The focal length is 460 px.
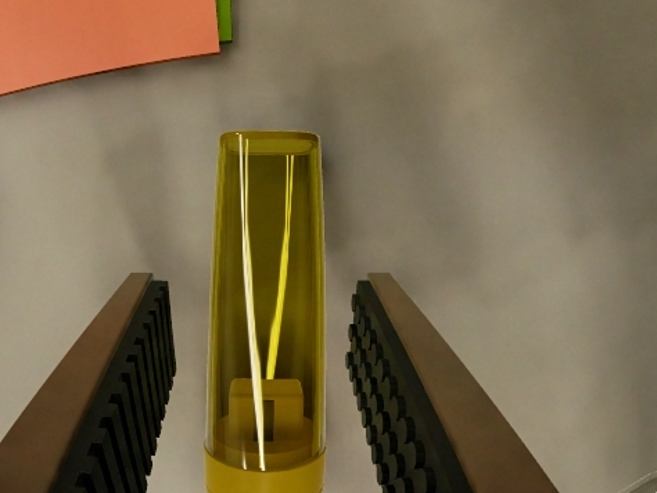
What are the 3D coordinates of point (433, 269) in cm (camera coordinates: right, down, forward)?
(2.5, 0.5, 10.7)

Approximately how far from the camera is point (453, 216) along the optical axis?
4.22 inches

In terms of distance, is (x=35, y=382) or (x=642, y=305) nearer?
(x=35, y=382)

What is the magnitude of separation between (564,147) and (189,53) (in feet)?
0.313

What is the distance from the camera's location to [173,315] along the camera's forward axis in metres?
0.100

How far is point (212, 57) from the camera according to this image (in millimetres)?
96

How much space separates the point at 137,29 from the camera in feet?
0.285

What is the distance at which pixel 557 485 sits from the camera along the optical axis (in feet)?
0.398

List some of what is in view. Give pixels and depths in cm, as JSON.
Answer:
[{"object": "yellow translucent container", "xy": [282, 259], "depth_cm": 8.0}]

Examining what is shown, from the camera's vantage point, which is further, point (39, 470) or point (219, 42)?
point (219, 42)

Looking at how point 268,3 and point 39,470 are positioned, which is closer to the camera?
point 39,470

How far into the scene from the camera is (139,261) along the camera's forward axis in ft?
0.320

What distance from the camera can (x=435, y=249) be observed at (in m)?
0.107

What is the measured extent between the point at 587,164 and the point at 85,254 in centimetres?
13.0

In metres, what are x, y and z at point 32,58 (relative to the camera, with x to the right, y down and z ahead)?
(-0.066, -0.044, 0.084)

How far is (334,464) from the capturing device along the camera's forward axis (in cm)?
10.9

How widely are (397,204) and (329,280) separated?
23 mm

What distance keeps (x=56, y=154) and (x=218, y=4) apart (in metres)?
0.051
